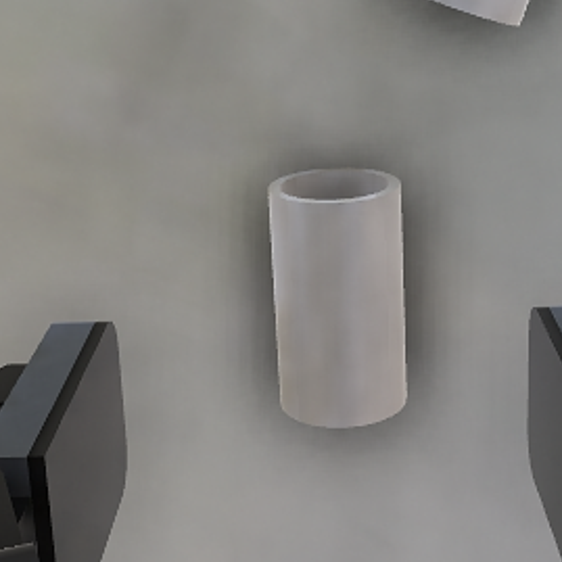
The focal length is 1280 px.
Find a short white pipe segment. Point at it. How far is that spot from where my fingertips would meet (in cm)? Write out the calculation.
Where the fingertips would meet: pixel (325, 401), depth ≈ 15.2 cm
Short white pipe segment: pixel (320, 337), depth ≈ 18.3 cm
Ahead = object depth - fingertip depth = 18.3 - 15.2 = 3.1 cm
Right of the fingertips ≈ -0.2 cm
Down from the fingertips ≈ -0.5 cm
Total distance = √(ahead² + right² + down²) = √(3.1² + (-0.2)² + (-0.5)²) = 3.1 cm
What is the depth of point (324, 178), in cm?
19.3
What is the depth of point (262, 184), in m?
0.195
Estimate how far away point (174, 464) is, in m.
0.207
